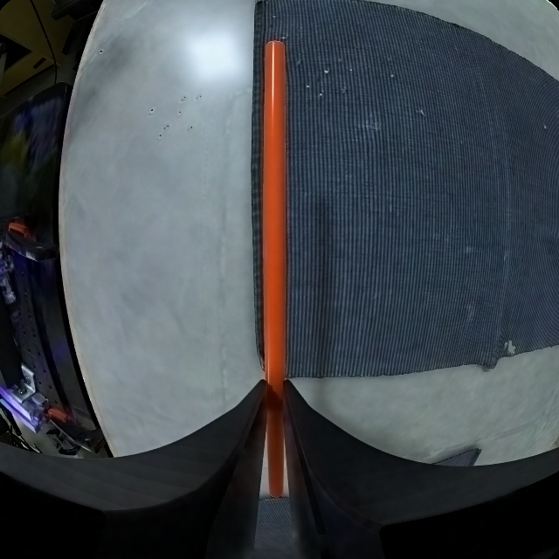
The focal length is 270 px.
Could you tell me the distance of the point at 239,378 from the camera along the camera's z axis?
0.210 metres

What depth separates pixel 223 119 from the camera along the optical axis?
16.9 cm

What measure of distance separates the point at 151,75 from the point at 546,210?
1.270 ft

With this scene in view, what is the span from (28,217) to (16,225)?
0.018 m

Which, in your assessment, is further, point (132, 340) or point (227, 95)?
point (132, 340)

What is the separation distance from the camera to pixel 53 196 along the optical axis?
0.673 feet

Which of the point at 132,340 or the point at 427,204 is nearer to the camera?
the point at 427,204

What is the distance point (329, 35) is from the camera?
147mm

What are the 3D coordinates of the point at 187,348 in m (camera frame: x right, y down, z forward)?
(-0.076, 0.056, 0.206)

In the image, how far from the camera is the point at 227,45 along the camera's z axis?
0.505ft

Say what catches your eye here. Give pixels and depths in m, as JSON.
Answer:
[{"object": "orange straw", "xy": [277, 118], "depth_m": 0.089}]

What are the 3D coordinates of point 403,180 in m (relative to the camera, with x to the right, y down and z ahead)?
(0.090, -0.072, 0.171)

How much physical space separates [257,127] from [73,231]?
18.3 centimetres

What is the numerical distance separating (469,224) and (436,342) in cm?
10.2

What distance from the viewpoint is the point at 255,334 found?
201 millimetres

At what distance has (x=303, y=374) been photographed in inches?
8.03

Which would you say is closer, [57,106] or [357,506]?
[357,506]

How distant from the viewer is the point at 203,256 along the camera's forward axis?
19.0 centimetres
